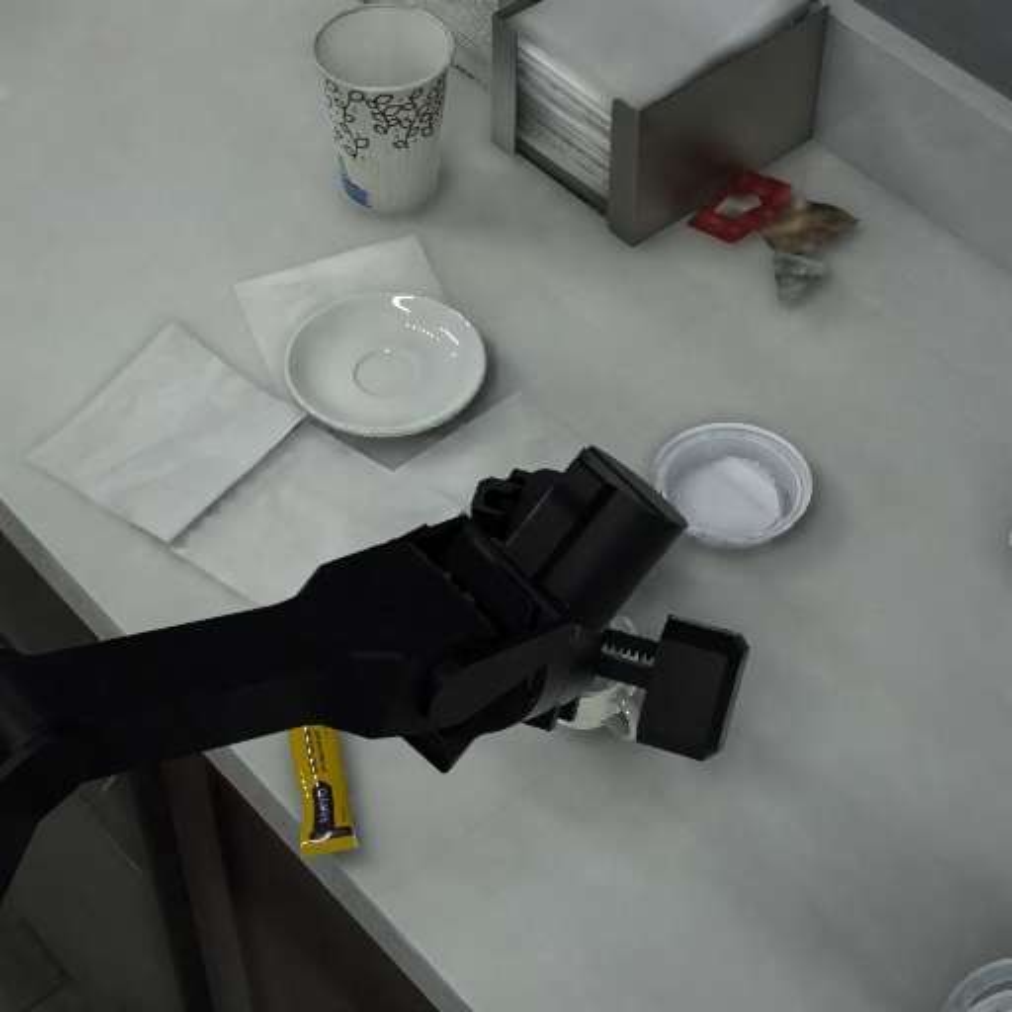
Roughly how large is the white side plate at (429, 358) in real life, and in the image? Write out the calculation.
Real span ≈ 12.1 cm
Edges: (284, 363), (485, 363)
Apparent span = 485 − 284 = 201 px
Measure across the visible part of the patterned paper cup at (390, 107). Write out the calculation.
Real span ≈ 7.5 cm
Edges: (330, 123), (444, 94)
Apparent span = √((444 − 330)² + (123 − 94)²) = 118 px
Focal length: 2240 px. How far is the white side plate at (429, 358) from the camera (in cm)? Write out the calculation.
Distance = focal length × real span ÷ apparent span = 2240 × 12.1 ÷ 201 = 134.8 cm
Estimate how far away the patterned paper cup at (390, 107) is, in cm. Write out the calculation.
Distance = focal length × real span ÷ apparent span = 2240 × 7.5 ÷ 118 = 142.4 cm
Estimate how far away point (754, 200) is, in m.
1.448
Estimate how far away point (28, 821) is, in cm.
80.2
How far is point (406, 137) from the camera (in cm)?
140.5
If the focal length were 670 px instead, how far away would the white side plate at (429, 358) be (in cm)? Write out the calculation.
Distance = focal length × real span ÷ apparent span = 670 × 12.1 ÷ 201 = 40.3 cm
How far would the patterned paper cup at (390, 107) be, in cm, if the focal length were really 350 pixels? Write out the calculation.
Distance = focal length × real span ÷ apparent span = 350 × 7.5 ÷ 118 = 22.2 cm
